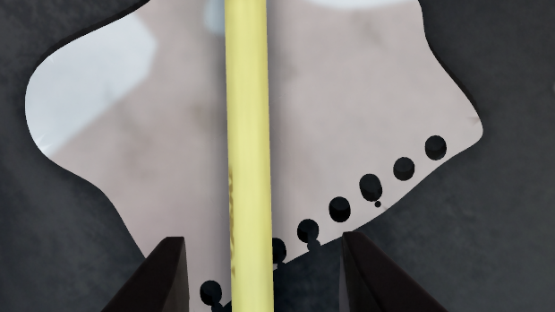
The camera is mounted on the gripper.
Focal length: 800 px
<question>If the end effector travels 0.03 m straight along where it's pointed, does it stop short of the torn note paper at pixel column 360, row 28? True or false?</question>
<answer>true</answer>
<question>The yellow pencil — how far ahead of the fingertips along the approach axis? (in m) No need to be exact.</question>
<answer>0.06 m along the approach axis.</answer>
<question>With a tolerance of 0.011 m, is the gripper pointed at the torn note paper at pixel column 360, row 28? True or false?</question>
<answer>false</answer>
